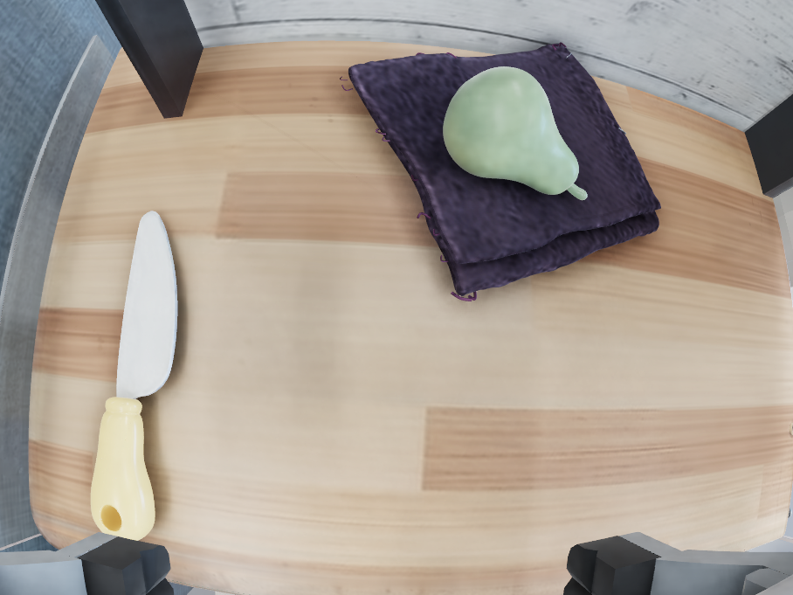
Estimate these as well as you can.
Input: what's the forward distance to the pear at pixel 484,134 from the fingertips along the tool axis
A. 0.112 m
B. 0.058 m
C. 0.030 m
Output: C.
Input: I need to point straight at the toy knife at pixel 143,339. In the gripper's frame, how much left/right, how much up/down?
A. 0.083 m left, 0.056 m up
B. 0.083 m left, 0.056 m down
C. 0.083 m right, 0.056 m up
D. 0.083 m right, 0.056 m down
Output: A.
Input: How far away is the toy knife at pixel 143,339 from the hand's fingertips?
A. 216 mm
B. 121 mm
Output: B.
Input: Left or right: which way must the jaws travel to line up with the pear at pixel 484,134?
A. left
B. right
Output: B.
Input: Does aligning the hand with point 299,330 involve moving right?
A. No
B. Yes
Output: A.
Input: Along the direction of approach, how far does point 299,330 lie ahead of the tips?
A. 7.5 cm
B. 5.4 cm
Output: A.
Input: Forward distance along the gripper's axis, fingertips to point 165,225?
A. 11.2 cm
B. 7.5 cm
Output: B.
